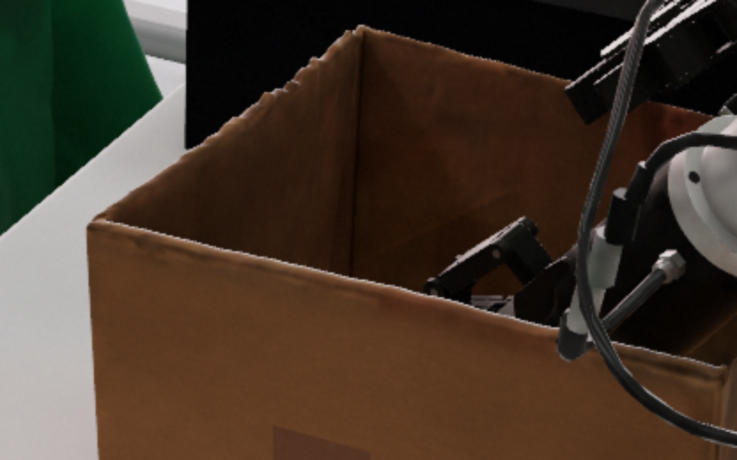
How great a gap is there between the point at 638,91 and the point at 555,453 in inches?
8.46

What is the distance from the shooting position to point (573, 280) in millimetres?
2813

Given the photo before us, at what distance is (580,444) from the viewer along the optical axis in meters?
2.784

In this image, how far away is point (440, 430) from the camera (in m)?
2.818

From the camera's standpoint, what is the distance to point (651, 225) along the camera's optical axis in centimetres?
275.8

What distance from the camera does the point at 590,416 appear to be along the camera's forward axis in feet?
9.102

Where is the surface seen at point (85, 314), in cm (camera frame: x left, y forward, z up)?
(13.7, 312.8, -4.1)

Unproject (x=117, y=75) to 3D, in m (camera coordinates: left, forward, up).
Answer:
(0.151, 3.882, 0.093)

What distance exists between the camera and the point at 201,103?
3279mm

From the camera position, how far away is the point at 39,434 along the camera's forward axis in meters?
3.018

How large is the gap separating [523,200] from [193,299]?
0.241 metres

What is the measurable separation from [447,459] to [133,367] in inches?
6.22

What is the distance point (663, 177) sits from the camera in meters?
2.758

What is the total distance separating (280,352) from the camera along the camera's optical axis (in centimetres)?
284.2

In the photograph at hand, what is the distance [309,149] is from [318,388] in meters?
0.210

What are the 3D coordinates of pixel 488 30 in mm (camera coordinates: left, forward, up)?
(-59, 3191, 99)
